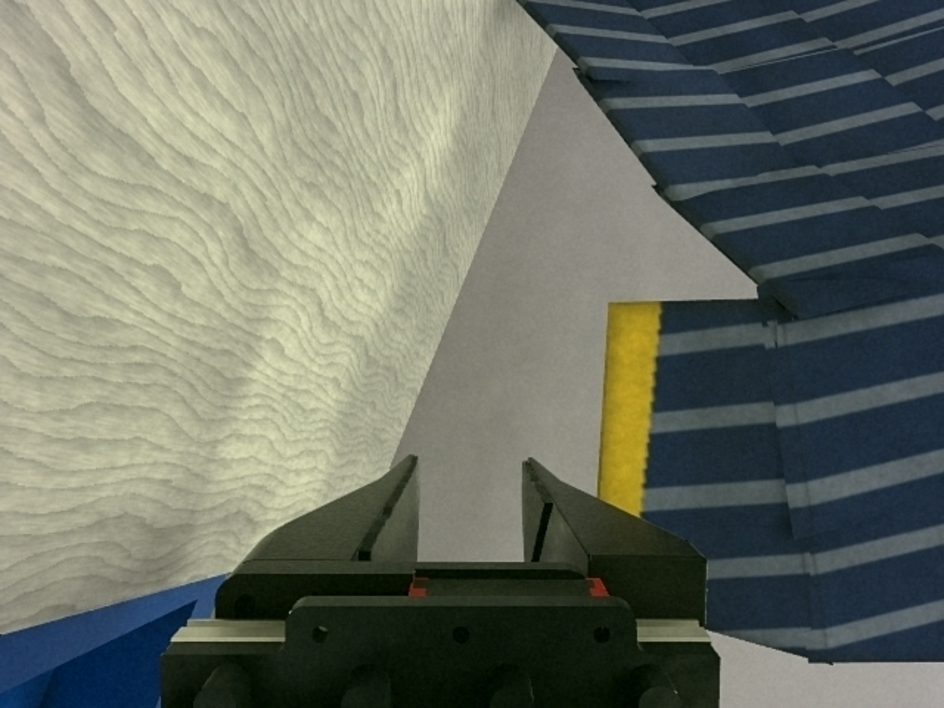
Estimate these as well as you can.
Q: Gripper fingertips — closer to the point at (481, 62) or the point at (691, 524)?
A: The point at (691, 524).
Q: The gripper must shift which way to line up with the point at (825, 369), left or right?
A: Right.
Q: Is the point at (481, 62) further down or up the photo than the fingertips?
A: Up.
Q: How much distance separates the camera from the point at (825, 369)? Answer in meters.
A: Roughly 0.20 m.
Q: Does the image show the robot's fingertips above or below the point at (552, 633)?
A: Above.
